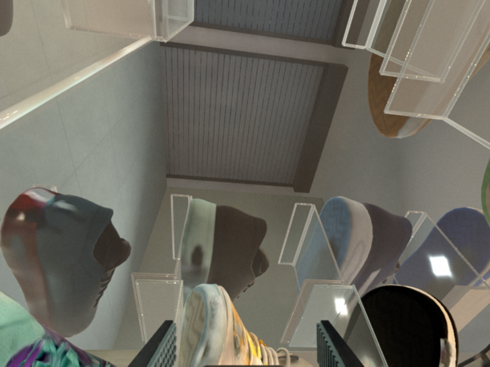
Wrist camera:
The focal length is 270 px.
<question>What two moves in the plane normal to the approach direction would put the TCP in line with point (19, 356)? (Unit: mm) Number only. Positive means right and up.</question>
<answer>[-151, -20]</answer>
<question>If the hand keeps moving straight where it points, how far until the fingertips are level with point (361, 299)? (Unit: mm) Number only.</question>
<answer>77</answer>
<question>Which way, and how far, should the hand shift sideways to be centered on point (361, 299)? (Unit: mm) Number only. Positive means right.</question>
<answer>104</answer>
<question>Is point (378, 319) on the left or right of the gripper as seen in the photo?</question>
<answer>right</answer>
<question>How far forward until the jaws are level with point (19, 356)? (Unit: mm) Number only.</question>
<answer>7</answer>
<question>How far does the TCP still need to travel forward to reach the level of point (378, 319)? (Unit: mm) Number only.</question>
<answer>53</answer>
